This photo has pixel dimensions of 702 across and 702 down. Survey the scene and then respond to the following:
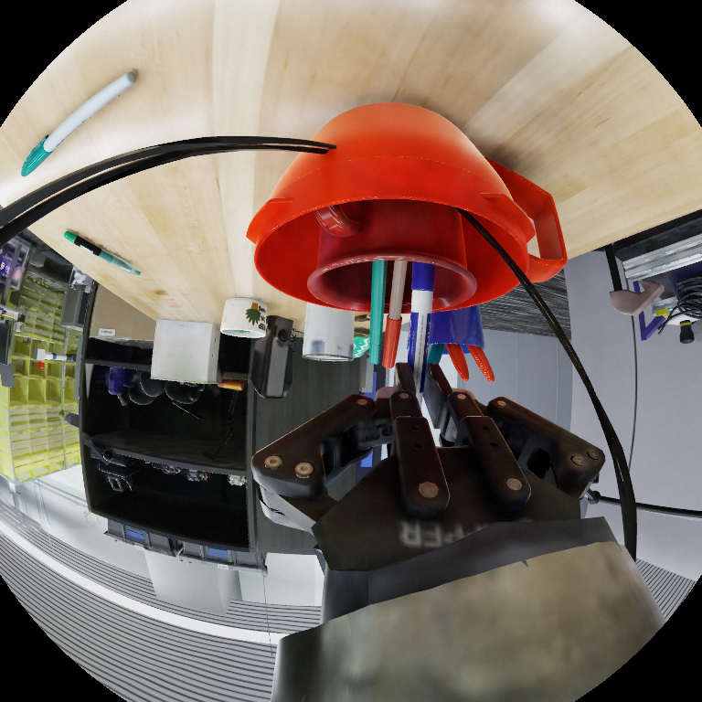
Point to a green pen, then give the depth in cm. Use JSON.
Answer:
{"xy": [381, 284], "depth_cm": 17.0}

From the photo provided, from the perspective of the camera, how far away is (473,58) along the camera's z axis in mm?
69

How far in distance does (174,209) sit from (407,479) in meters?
0.26

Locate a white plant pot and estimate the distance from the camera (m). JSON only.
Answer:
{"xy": [247, 309], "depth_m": 0.442}

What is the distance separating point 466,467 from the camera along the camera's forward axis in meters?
0.08

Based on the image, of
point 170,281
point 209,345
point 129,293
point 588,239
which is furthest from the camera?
point 209,345

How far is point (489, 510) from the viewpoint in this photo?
2.54 inches

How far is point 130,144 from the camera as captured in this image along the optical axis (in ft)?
0.36

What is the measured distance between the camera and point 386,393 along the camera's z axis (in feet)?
0.44

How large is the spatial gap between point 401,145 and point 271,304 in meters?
0.45

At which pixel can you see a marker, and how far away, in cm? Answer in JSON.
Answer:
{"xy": [418, 346], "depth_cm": 15.4}

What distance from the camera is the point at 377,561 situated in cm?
5.2

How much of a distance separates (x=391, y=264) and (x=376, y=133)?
11.2 cm

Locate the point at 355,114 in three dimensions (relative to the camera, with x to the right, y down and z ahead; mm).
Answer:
(2, -106, 98)

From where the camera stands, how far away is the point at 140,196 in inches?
6.47

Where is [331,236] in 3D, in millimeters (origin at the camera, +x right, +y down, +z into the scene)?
(-9, -54, 127)

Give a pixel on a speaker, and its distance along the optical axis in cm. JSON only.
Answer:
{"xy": [277, 346], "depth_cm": 57.6}

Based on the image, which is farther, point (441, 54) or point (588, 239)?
point (588, 239)

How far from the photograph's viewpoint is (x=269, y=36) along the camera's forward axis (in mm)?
63

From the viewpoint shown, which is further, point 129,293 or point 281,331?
point 281,331

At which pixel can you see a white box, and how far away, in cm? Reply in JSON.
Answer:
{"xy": [170, 360], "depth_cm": 61.6}

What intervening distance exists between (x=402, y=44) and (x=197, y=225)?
224mm
